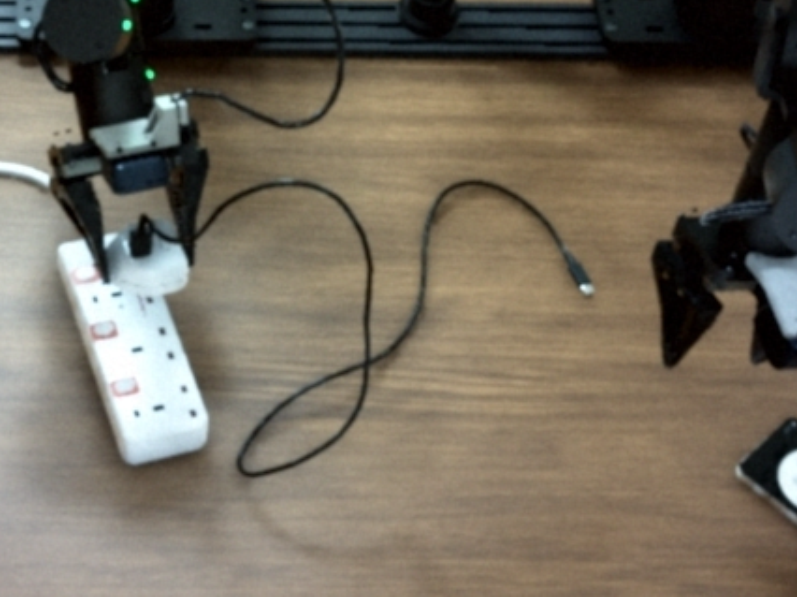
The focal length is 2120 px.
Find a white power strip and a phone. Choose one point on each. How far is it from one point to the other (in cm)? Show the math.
White power strip: pixel (144, 388), depth ≈ 151.3 cm
Phone: pixel (782, 461), depth ≈ 153.6 cm
Gap across the image ≈ 46.5 cm
Depth gap = 153.6 - 151.3 = 2.3 cm
Total distance = sqrt(gap across the image^2 + depth gap^2) = sqrt(46.5^2 + 2.3^2) = 46.6 cm
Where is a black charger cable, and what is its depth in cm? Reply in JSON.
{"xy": [272, 184], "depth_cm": 137.5}
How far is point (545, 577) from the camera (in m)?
1.466
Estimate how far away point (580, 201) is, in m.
1.701
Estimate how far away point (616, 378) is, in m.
1.585
